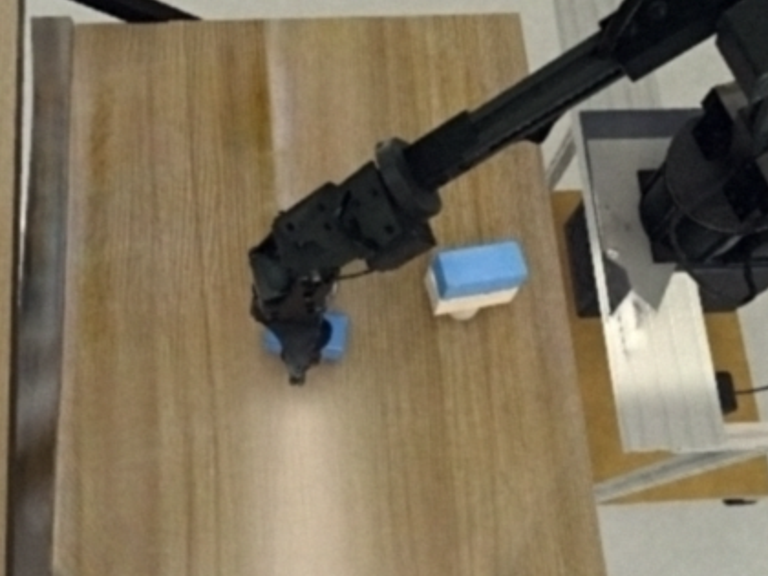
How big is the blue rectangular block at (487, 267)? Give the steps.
Actual span ≈ 6.5 cm
Opposite edges: (433, 277), (524, 261)
Apparent span = √((524 - 433)² + (277 - 261)²) = 92 px
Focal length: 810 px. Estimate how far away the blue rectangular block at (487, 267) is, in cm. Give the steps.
Distance = focal length × actual span / apparent span = 810 × 6.5 / 92 = 57.2 cm
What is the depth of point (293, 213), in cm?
46.3
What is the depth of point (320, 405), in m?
0.630
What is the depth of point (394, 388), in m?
0.637
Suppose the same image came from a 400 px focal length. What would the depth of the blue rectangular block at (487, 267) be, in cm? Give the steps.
Distance = focal length × actual span / apparent span = 400 × 6.5 / 92 = 28.3 cm
